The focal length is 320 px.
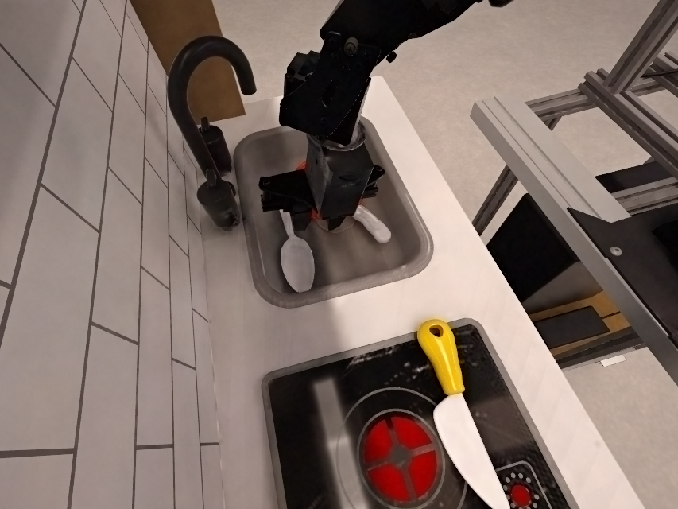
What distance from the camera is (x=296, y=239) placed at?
0.369 metres

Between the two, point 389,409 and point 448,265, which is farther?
point 448,265

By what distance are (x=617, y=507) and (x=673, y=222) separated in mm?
215

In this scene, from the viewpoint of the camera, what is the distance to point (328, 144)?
0.200m

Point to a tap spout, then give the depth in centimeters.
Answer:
[225,47], 25.7 centimeters

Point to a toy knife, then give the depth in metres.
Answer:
(459, 445), 0.229 metres

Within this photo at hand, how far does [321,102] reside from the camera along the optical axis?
17.1 centimetres

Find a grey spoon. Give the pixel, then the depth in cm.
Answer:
(291, 262), 36.1 cm

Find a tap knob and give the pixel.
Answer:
(215, 207)

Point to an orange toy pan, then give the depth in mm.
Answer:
(373, 227), 340 mm

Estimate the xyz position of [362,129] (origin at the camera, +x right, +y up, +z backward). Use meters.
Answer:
(0.014, 0.082, -0.213)

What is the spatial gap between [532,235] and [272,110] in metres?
0.445

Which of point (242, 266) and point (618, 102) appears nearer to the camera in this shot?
point (242, 266)

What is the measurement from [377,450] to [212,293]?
0.626ft

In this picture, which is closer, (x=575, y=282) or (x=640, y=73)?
(x=640, y=73)

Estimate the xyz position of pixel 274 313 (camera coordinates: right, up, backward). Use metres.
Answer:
(-0.059, -0.053, -0.288)

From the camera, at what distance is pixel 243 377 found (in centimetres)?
26.1

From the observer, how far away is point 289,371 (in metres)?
0.258

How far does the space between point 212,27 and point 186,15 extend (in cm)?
2.6

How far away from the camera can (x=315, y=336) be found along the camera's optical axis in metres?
0.278

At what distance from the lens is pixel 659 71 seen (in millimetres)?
402

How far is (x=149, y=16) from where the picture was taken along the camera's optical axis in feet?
1.008
